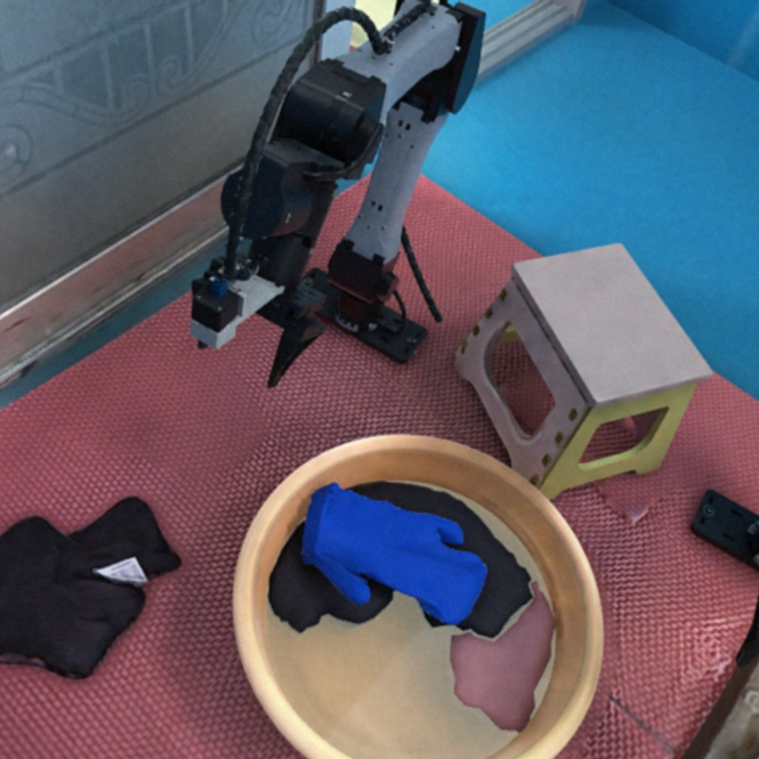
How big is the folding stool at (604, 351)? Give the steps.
True size: about 25.5 cm
Edges: (496, 430), (667, 307)
Size in pixels = sqrt((667 - 496)^2 + (430 - 307)^2) = 211 px
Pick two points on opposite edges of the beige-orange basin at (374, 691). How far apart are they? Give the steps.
True size: about 37.3 cm
Edges: (233, 600), (600, 600)
Size in pixels = 600 - 233 = 367 px
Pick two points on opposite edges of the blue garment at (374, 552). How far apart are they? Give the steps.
True size: about 19.9 cm
Edges: (303, 529), (481, 588)
Size in pixels = sqrt((481 - 303)^2 + (588 - 529)^2) = 188 px
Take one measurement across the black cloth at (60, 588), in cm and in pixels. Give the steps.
True size: about 19.5 cm
Edges: (34, 515), (92, 674)
Size in pixels = sqrt((92 - 34)^2 + (674 - 515)^2) = 169 px
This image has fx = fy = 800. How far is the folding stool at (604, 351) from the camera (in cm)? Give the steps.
Depth = focal length * true size / size in pixels = 800 * 25.5 / 211 = 96.7 cm
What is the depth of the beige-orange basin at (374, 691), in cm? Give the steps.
Depth = focal length * true size / size in pixels = 800 * 37.3 / 367 = 81.3 cm
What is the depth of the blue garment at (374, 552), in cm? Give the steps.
Depth = focal length * true size / size in pixels = 800 * 19.9 / 188 = 84.7 cm
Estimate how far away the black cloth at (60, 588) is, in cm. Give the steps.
Depth = focal length * true size / size in pixels = 800 * 19.5 / 169 = 92.3 cm
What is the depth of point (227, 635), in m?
0.874
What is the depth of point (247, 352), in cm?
109.6
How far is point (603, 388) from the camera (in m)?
0.867
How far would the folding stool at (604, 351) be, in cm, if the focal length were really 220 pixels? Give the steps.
Depth = focal length * true size / size in pixels = 220 * 25.5 / 211 = 26.6 cm
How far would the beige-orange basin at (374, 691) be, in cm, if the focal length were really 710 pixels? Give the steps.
Depth = focal length * true size / size in pixels = 710 * 37.3 / 367 = 72.2 cm
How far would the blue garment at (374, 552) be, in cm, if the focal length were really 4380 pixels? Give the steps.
Depth = focal length * true size / size in pixels = 4380 * 19.9 / 188 = 463.6 cm
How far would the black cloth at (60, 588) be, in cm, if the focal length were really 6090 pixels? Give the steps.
Depth = focal length * true size / size in pixels = 6090 * 19.5 / 169 = 702.7 cm
